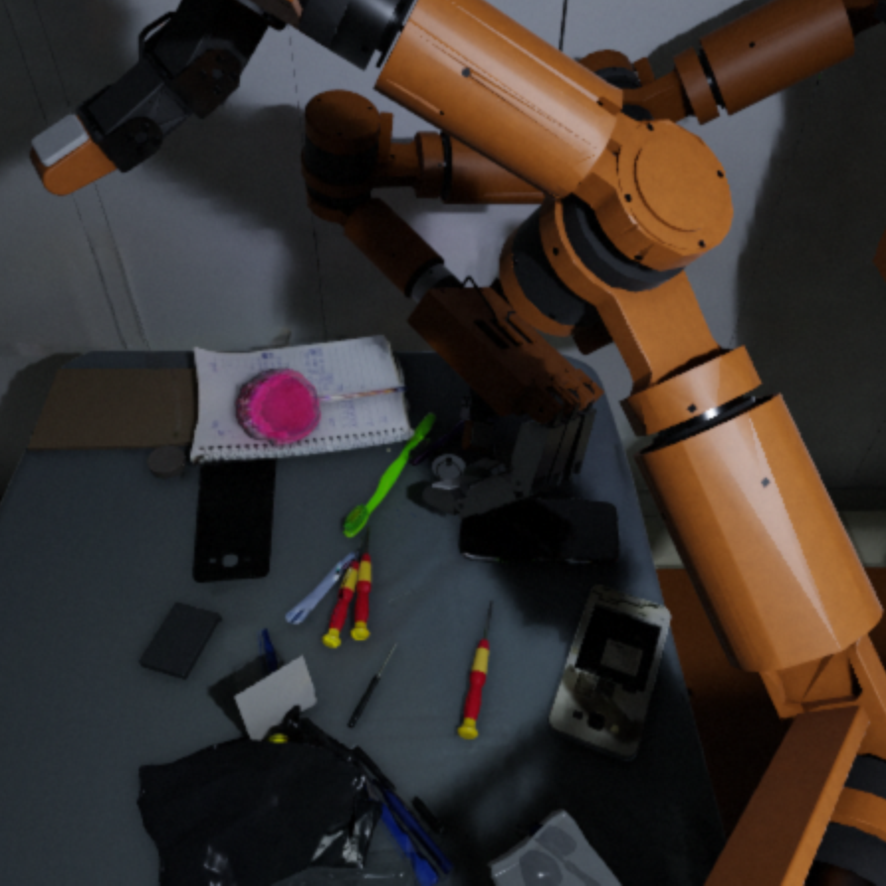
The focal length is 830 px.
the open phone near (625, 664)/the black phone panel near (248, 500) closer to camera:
the open phone
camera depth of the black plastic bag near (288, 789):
0.58 m
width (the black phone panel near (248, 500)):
0.07 m
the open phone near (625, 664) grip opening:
0.07 m
